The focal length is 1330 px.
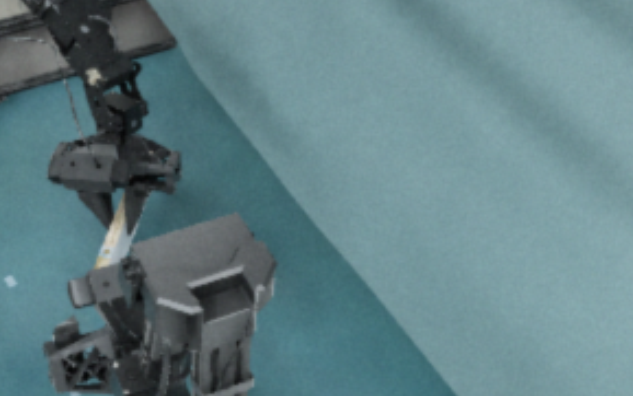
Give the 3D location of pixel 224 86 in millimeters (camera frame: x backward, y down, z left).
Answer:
(-1906, -160, 132)

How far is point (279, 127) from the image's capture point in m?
1.784

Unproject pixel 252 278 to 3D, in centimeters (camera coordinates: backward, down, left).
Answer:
(-97.9, 5.9, 4.6)

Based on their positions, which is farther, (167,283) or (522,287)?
(522,287)

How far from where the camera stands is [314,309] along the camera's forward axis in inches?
64.02

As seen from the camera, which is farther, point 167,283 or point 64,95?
point 64,95

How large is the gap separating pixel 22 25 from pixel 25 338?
2.124ft

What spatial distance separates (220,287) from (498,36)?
0.426 meters

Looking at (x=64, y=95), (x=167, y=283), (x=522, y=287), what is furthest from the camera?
(x=64, y=95)

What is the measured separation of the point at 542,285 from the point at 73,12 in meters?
0.612

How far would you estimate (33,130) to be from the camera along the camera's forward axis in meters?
1.867

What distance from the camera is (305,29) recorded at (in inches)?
64.38

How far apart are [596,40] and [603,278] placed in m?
0.235

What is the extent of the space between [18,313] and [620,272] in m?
0.752

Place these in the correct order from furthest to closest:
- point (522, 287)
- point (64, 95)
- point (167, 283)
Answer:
1. point (64, 95)
2. point (522, 287)
3. point (167, 283)

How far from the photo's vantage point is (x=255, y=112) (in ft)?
6.030

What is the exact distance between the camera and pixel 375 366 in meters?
1.561

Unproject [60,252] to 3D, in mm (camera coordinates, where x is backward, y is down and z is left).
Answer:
(-1686, 69, 322)

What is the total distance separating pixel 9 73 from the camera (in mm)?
1967

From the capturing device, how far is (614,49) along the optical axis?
110.8cm

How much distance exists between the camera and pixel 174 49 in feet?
6.578

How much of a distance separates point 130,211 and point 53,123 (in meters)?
0.344
